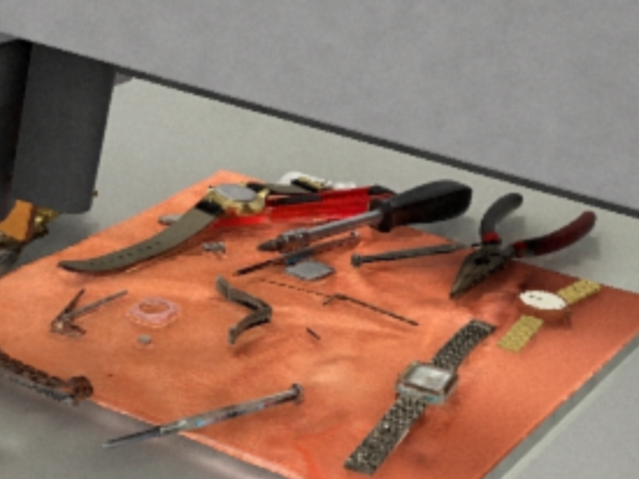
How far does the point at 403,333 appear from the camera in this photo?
75.2 centimetres

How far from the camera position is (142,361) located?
27.32 inches

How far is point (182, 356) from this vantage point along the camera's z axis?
0.70 meters

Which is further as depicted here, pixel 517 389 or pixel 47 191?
pixel 517 389

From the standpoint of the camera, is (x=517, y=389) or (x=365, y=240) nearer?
(x=517, y=389)

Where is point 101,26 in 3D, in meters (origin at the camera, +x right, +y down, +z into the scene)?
(-0.038, -0.037, 0.259)

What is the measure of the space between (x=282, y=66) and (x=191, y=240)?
0.58 m

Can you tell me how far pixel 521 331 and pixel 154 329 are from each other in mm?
182

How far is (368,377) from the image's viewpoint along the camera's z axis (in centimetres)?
70.3

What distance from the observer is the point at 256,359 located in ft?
2.33

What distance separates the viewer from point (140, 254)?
0.80 metres

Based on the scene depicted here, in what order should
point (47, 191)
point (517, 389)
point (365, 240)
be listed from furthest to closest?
point (365, 240), point (517, 389), point (47, 191)

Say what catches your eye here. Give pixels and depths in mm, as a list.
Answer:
- silver watch [438,384]: 689 mm
- leather strap watch [200,212]: 830 mm
- long nose pliers [493,256]: 833 mm
- small screwdriver [249,408]: 651 mm

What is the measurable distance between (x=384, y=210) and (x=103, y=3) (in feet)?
2.00

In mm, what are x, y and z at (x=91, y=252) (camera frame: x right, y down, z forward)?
(-121, 7, 801)

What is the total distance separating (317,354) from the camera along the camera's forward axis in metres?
0.72

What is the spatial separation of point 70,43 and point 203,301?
1.656 ft

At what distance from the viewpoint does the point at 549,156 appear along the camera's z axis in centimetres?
25.0
